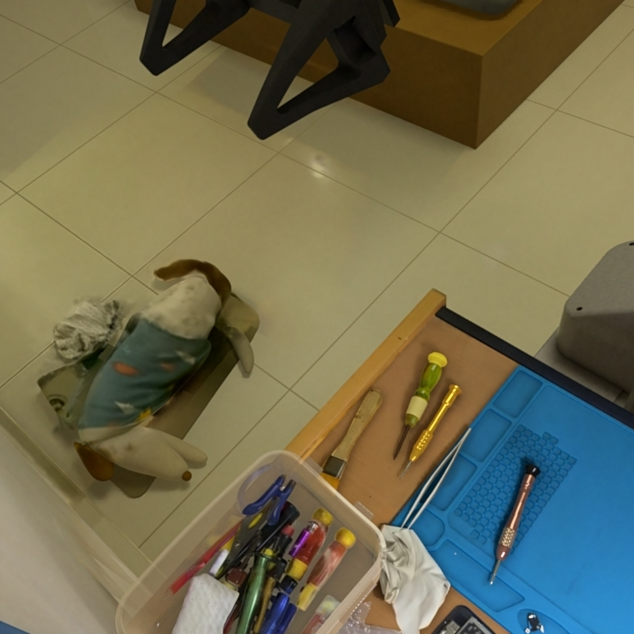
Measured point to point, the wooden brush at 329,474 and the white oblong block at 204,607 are 6.6 inches apart.
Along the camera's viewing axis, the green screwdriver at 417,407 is 26.6 inches out.
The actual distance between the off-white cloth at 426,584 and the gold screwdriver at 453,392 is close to 7.5 inches.
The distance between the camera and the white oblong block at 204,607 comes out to 22.1 inches.
